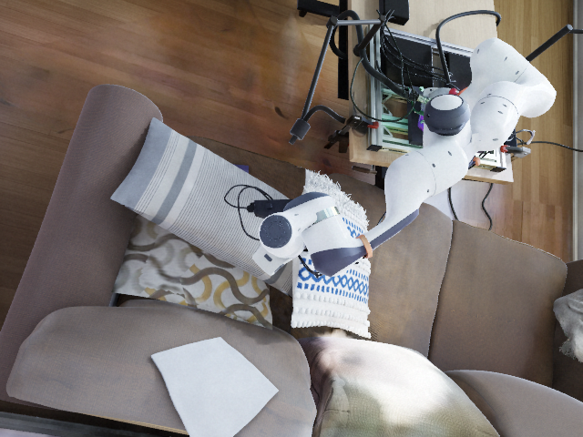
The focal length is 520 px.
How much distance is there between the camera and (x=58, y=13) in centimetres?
226.8

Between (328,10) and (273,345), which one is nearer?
(273,345)

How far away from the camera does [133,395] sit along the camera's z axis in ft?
3.707

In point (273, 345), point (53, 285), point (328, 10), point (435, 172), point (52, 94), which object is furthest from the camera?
point (328, 10)

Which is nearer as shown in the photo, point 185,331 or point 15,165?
point 185,331

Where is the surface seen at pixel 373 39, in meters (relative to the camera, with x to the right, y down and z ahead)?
(0.280, -0.609, 1.766)

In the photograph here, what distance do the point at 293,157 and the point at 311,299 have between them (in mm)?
1129

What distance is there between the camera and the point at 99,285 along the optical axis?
1.340 metres

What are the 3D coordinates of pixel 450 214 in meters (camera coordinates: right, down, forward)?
(0.793, -0.020, 2.592)

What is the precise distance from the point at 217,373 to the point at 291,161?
1.367m

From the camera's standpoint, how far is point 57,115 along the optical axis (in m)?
2.140

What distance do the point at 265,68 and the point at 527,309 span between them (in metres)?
1.576

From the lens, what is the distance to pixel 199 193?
138.4 centimetres

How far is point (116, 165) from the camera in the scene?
1414 millimetres

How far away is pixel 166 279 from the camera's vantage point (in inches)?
56.54

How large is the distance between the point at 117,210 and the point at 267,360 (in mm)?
565

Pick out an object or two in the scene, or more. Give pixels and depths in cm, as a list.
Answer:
- white cloth [206,385]: 117.2 cm

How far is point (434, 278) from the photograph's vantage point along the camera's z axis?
1.929 m
